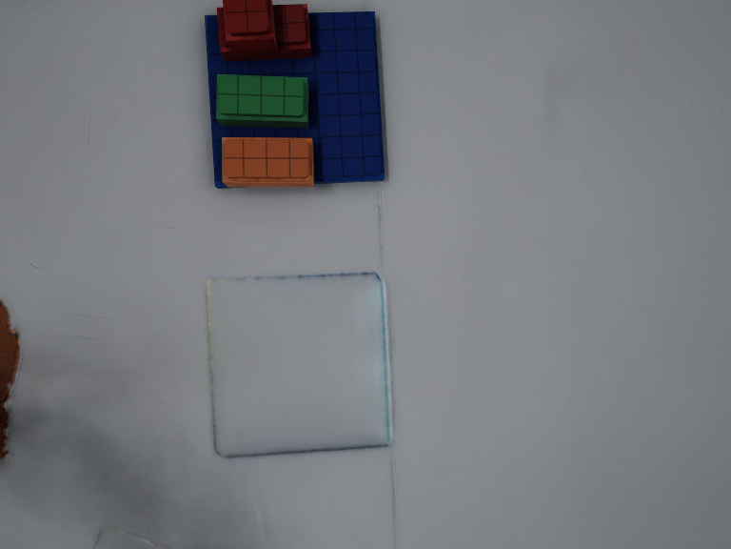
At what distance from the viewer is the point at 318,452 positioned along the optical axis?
1.200 feet

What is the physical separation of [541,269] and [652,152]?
13.4 cm

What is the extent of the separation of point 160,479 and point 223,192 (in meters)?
0.224

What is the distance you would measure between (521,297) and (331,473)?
0.203m

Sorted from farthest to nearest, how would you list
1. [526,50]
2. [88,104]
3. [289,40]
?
[526,50], [88,104], [289,40]

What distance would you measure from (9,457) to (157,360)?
129 millimetres

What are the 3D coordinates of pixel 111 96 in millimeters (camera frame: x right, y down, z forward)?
(-192, -134, 355)

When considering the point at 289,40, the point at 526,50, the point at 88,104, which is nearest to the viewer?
the point at 289,40

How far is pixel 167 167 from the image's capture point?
0.358 m

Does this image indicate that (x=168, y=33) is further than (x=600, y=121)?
No

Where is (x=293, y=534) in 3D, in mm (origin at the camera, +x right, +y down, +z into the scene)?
(-56, 201, 364)

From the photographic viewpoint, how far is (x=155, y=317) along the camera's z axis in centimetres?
35.7

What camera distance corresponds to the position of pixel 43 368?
0.352m

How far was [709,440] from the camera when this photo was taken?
15.25 inches

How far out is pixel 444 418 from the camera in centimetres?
37.2

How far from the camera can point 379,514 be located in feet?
1.210

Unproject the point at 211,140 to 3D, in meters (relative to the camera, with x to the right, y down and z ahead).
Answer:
(-0.118, -0.102, 0.360)

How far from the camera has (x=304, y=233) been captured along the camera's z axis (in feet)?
1.198

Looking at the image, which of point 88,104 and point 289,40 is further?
point 88,104

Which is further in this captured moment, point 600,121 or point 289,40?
point 600,121

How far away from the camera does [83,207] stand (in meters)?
0.354

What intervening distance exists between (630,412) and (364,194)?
27.8cm

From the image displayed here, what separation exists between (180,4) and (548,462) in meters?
0.459
